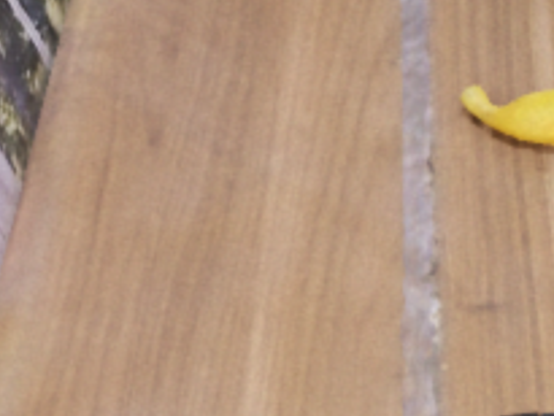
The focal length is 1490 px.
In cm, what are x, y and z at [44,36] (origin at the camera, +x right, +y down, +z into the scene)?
(-16.5, -12.2, 106.9)

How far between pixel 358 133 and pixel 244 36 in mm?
139

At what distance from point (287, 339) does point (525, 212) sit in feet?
0.50

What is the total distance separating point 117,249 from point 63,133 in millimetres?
124

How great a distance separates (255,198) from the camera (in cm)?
91.0

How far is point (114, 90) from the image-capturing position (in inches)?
40.04

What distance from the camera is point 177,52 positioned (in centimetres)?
102.6

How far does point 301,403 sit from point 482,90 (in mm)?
230

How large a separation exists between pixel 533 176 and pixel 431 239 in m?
0.07

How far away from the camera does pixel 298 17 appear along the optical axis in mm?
1015

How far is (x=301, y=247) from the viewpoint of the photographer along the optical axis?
872mm

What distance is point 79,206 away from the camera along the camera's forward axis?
949 mm

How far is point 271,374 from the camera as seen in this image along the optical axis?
32.11 inches

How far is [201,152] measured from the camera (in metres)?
0.95

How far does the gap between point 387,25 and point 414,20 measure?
0.02 meters

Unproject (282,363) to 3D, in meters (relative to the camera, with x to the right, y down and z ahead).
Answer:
(0.003, 0.085, 0.819)

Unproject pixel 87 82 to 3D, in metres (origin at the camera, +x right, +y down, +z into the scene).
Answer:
(-0.130, -0.086, 1.031)

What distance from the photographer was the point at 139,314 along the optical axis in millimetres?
873
